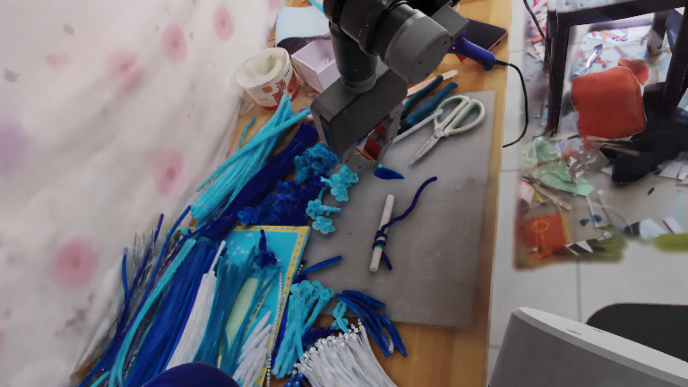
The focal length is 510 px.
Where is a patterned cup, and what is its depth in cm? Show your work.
Pixel: (273, 69)
Endpoints: (247, 92), (291, 67)
Span in pixels = √((291 − 247)² + (92 − 67)²) = 51 px
Actual span ≈ 10.7 cm
Depth = focal length × actual span / span in pixels = 510 × 10.7 / 51 = 107.0 cm
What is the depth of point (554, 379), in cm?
14.6
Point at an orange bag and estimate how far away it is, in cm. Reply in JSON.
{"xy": [612, 96], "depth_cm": 153.3}
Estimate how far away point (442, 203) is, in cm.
80.4
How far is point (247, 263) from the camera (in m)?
0.839
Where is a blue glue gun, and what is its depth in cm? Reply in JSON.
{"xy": [486, 61], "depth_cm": 92.5}
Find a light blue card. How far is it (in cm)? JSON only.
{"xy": [237, 246], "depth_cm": 87.7}
